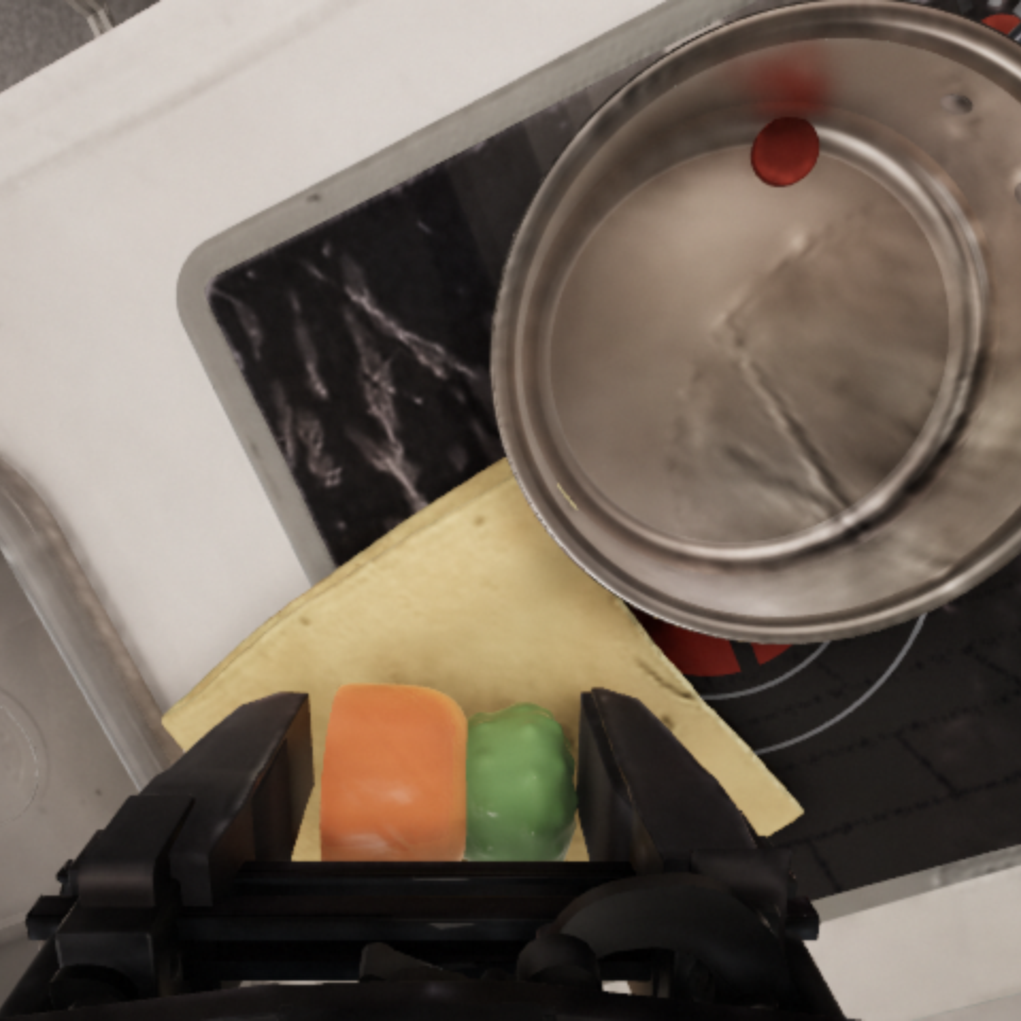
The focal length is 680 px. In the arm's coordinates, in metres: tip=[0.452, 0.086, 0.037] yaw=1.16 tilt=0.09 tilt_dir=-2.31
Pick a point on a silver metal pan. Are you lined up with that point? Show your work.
Silver metal pan: pixel (781, 462)
Where the gripper would land: (442, 704)
Gap right in the picture ≈ 0.068 m
Gap up in the picture ≈ 0.051 m
Picture right, in the arm's axes = (cos(yaw), sin(yaw)) = (cos(1.16), sin(1.16)) = (0.399, 0.917)
Picture up, in the arm's axes = (-sin(yaw), cos(yaw)) = (-0.917, 0.399)
Move = gap right × picture right + gap up × picture up = 0.068 × (0.399, 0.917) + 0.051 × (-0.917, 0.399) = (-0.020, 0.083) m
New position = tip + move = (0.452, 0.086) + (-0.020, 0.083) = (0.432, 0.169) m
Length of the move = √((-0.020)² + 0.083²) = 0.085 m
Lined up (within 0.02 m)? 0.085 ≥ 0.02, so no
